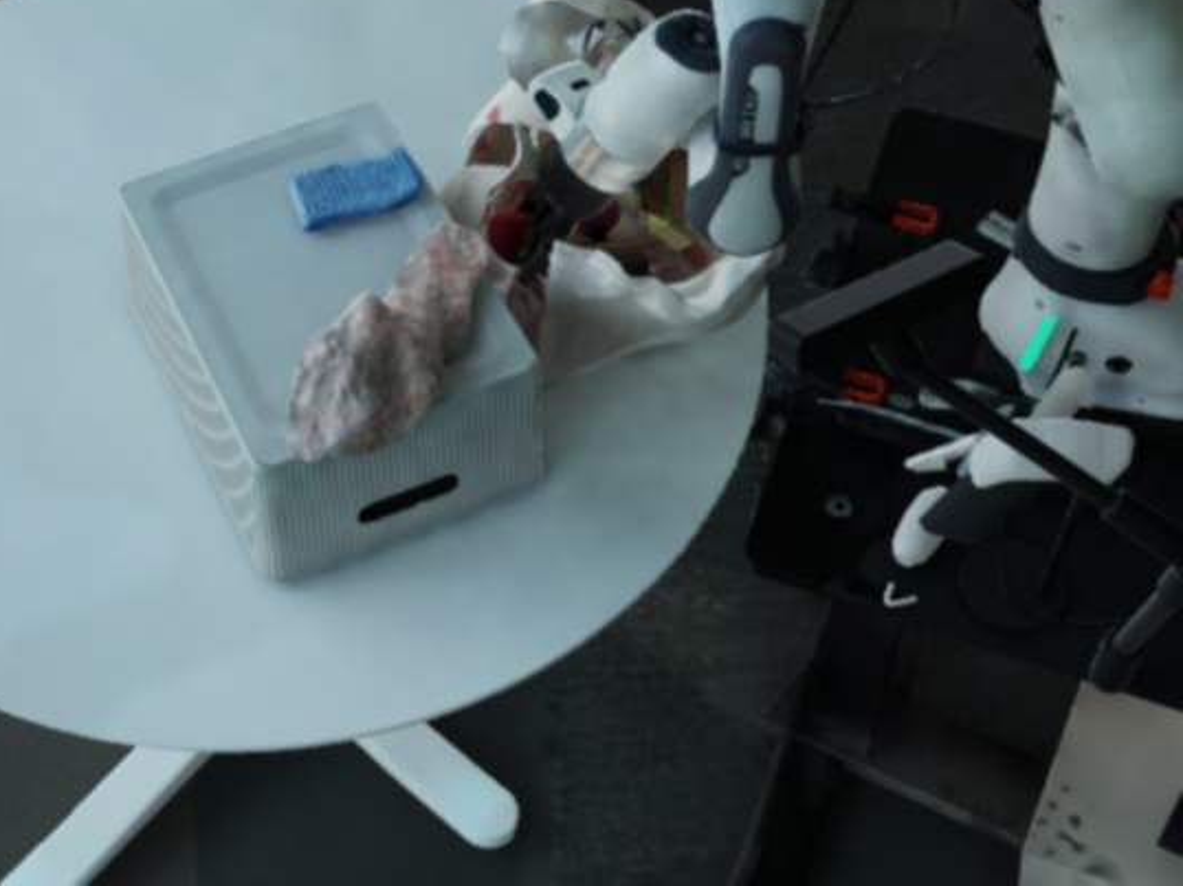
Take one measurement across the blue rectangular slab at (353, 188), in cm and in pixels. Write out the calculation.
Real size ≈ 11.7 cm
Endpoints: (294, 206), (417, 171)
Size in pixels = sqrt((417 - 294)^2 + (206 - 171)^2) = 128 px
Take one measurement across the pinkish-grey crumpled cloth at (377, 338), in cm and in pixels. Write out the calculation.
Real size ≈ 10.9 cm
Endpoints: (347, 306), (435, 399)
Size in pixels = sqrt((435 - 347)^2 + (399 - 306)^2) = 128 px
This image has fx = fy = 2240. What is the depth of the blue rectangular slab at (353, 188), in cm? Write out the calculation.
Depth = focal length * real size / size in pixels = 2240 * 11.7 / 128 = 204.8 cm
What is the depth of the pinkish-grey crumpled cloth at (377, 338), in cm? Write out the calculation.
Depth = focal length * real size / size in pixels = 2240 * 10.9 / 128 = 190.8 cm
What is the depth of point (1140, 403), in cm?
198.8
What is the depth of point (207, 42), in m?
2.412
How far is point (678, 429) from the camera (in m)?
2.065
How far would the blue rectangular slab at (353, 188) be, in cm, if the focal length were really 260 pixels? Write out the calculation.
Depth = focal length * real size / size in pixels = 260 * 11.7 / 128 = 23.8 cm
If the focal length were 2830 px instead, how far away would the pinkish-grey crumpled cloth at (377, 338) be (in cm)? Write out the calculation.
Depth = focal length * real size / size in pixels = 2830 * 10.9 / 128 = 241.0 cm
